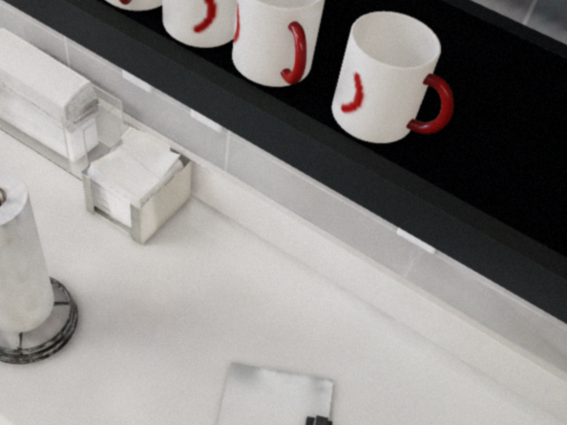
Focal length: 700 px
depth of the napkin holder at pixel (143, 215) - 130 cm
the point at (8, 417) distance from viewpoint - 112 cm
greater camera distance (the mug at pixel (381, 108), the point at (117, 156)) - The point at (117, 156)
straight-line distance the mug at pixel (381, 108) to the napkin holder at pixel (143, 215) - 75 cm
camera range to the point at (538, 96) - 76 cm
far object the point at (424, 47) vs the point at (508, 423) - The point at (508, 423)
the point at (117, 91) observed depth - 140 cm
